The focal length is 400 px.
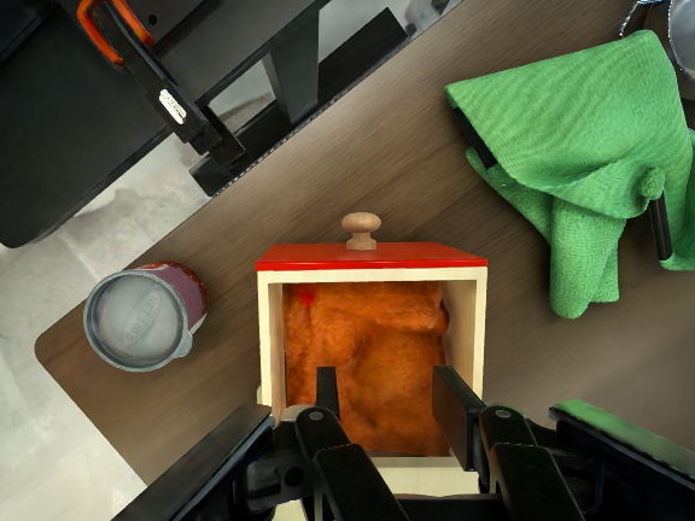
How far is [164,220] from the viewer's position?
969mm

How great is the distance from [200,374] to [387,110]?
9.49 inches

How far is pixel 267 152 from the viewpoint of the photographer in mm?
943

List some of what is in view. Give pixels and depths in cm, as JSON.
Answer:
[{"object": "green towel", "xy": [564, 116], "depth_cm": 25.2}, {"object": "purple can", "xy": [179, 271], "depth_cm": 26.7}]

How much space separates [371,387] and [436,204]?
0.457 feet

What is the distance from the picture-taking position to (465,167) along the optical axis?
296mm

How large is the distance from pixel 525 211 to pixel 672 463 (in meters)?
0.221

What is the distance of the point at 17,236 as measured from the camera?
25.2 centimetres

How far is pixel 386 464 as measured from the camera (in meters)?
0.205

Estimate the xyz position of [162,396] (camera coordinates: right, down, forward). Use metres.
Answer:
(-0.146, 0.107, 0.301)

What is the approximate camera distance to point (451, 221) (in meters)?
0.300

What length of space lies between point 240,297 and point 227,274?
2.0 cm

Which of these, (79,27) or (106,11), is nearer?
(106,11)

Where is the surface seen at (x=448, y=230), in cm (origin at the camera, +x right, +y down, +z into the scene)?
(7.2, -2.2, 30.1)

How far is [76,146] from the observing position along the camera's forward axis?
24.7cm

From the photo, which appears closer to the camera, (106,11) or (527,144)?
(106,11)

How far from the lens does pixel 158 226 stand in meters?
0.970

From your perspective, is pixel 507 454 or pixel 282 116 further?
pixel 282 116
